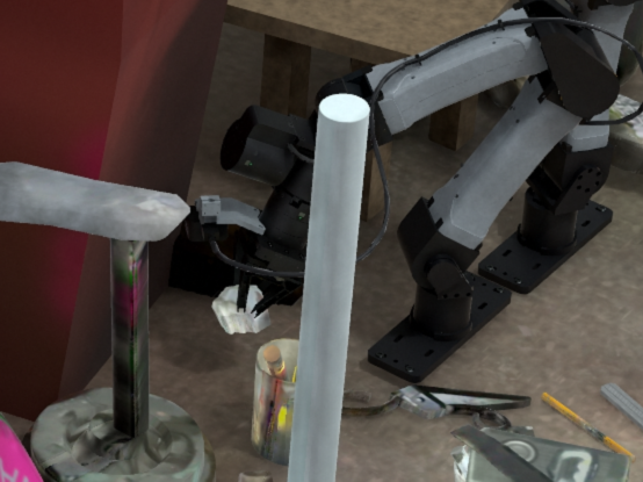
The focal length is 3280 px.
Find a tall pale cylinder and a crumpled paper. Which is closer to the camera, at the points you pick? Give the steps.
Tall pale cylinder: pixel (341, 174), depth ≈ 261.2 cm
Crumpled paper: pixel (228, 303), depth ≈ 350.0 cm
Depths: 261.2 < 350.0
Answer: tall pale cylinder
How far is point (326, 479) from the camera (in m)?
2.803
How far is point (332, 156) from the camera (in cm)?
260.2
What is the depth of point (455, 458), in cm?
332.4
